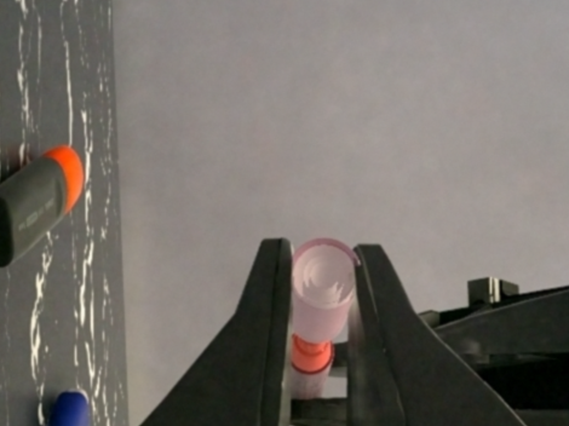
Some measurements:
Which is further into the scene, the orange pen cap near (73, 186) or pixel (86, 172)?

pixel (86, 172)

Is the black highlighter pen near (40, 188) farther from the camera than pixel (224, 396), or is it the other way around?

the black highlighter pen near (40, 188)

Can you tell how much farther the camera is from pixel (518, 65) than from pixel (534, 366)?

14.5in

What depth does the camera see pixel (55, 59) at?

19.3in

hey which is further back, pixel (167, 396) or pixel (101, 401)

pixel (101, 401)

